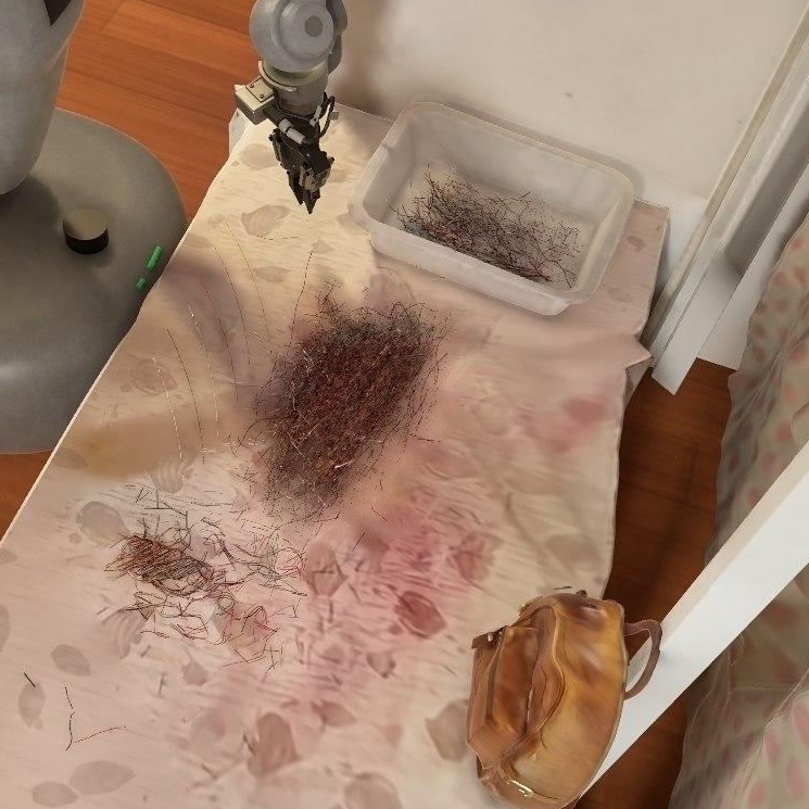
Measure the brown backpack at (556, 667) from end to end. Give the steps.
Real size ~ 23.3 cm
Endpoints: (487, 790), (596, 598)
Size in pixels = sqrt((596 - 487)**2 + (790 - 598)**2) = 221 px
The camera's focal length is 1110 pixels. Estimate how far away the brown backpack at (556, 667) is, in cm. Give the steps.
Distance = focal length * real size / size in pixels = 1110 * 23.3 / 221 = 117.0 cm
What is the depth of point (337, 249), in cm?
156.7
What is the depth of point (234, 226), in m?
1.563
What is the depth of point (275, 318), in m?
1.485
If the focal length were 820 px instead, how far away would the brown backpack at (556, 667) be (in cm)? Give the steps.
Distance = focal length * real size / size in pixels = 820 * 23.3 / 221 = 86.5 cm
